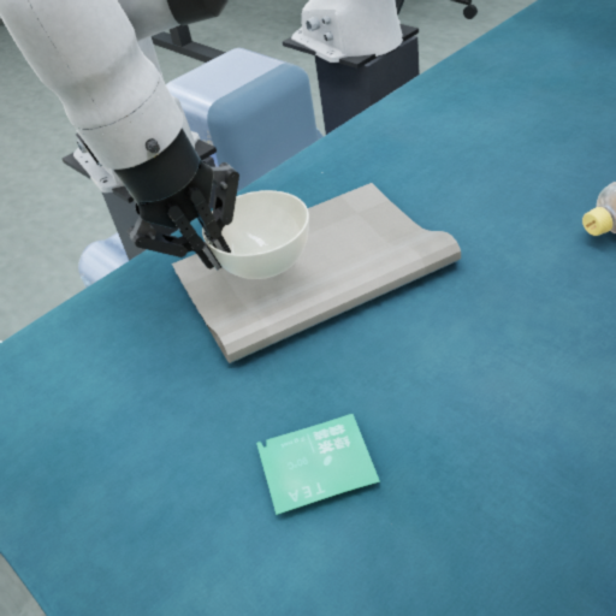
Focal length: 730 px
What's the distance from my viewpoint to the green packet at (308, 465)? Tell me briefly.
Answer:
Somewhere near 68.8 centimetres.
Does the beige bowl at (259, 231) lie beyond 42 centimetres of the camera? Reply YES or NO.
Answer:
YES
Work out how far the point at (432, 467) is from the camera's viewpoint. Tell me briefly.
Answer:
It's 67.7 centimetres away.
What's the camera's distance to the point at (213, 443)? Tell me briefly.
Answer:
Somewhere near 73.4 centimetres.
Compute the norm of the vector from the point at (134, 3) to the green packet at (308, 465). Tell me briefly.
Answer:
I'd say 43.8 centimetres.
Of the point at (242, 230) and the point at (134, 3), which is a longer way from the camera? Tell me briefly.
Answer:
It's the point at (242, 230).
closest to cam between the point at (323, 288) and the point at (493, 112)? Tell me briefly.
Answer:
Should be the point at (323, 288).
